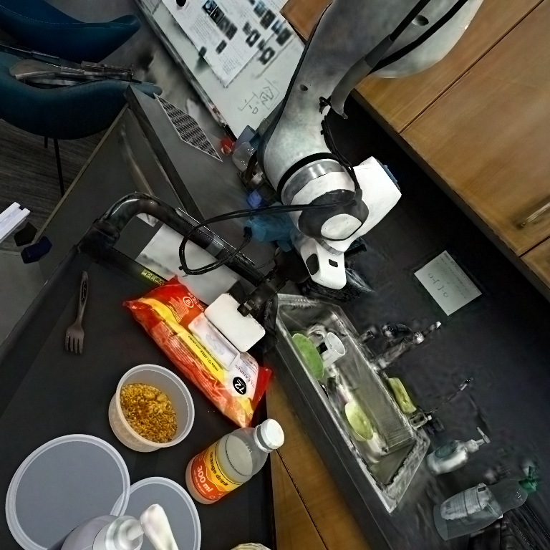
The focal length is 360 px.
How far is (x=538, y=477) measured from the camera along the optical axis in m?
1.030

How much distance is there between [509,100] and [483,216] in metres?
0.290

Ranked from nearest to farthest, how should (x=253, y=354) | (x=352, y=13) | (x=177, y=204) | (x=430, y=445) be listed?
(x=352, y=13) → (x=253, y=354) → (x=177, y=204) → (x=430, y=445)

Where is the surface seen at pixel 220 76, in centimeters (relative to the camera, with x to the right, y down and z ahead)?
(-30.5, -111.8, 204.1)

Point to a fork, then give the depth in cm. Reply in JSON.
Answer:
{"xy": [72, 333], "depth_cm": 50.8}

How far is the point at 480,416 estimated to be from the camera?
1.119 meters

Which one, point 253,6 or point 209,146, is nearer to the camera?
point 209,146

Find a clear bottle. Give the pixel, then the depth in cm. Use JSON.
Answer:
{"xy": [471, 515], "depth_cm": 77.5}

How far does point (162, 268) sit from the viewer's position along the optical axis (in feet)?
2.646

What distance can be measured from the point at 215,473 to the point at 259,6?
2238 mm

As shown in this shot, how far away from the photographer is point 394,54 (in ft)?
0.968

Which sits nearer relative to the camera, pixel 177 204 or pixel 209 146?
pixel 177 204

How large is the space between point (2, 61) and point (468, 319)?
222.5 centimetres

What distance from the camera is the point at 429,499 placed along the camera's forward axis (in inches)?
34.51

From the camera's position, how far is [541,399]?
104.2 centimetres

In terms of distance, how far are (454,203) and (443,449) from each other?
2.499 ft

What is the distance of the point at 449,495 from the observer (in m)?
0.969

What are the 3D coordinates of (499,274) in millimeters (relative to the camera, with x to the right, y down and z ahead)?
(698, -1, 1123)

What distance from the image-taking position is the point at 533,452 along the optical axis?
104.1 cm
